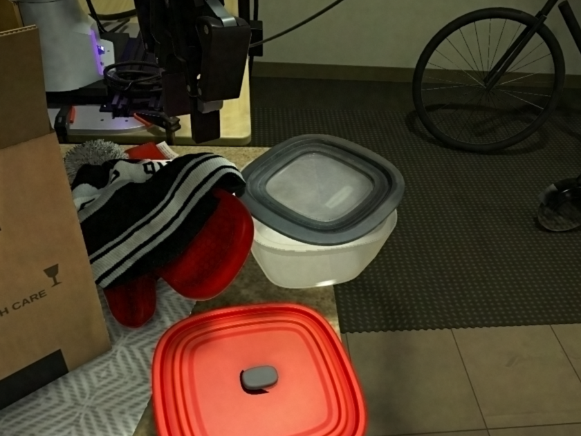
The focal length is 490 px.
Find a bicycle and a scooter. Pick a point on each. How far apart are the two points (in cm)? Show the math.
Bicycle: pixel (455, 26), depth ~ 210.7 cm
Scooter: pixel (558, 205), depth ~ 194.4 cm
Difference across the image ~ 85.5 cm
Depth difference = 210.7 - 194.4 = 16.3 cm
Straight-line distance = sqrt(difference across the image**2 + depth difference**2) = sqrt(85.5**2 + 16.3**2) = 87.0 cm
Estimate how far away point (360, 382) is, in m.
1.446
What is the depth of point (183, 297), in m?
0.541
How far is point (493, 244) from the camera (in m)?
1.954
